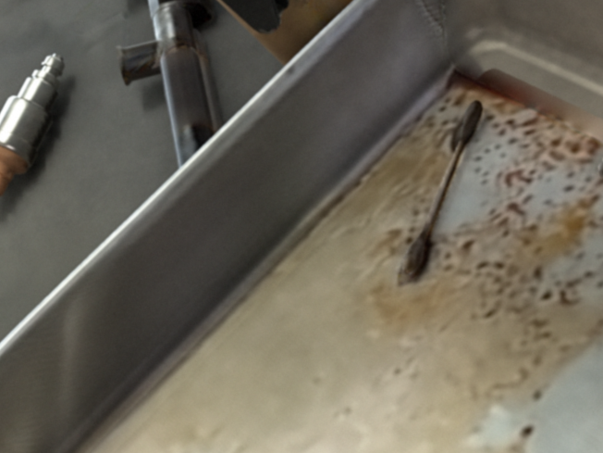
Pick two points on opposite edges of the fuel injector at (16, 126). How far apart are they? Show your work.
Real size: about 2.4 cm
Endpoints: (1, 112), (39, 147)
Size in pixels = sqrt((39 - 1)^2 + (147 - 112)^2) = 52 px
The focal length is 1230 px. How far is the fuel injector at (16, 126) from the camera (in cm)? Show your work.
Distance from the camera = focal length * real size / size in pixels = 1230 * 2.4 / 52 = 56.8 cm
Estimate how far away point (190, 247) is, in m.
0.434
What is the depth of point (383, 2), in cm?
44.7
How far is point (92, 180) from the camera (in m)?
0.544
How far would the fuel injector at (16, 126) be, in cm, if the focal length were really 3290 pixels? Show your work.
Distance from the camera = focal length * real size / size in pixels = 3290 * 2.4 / 52 = 151.8 cm
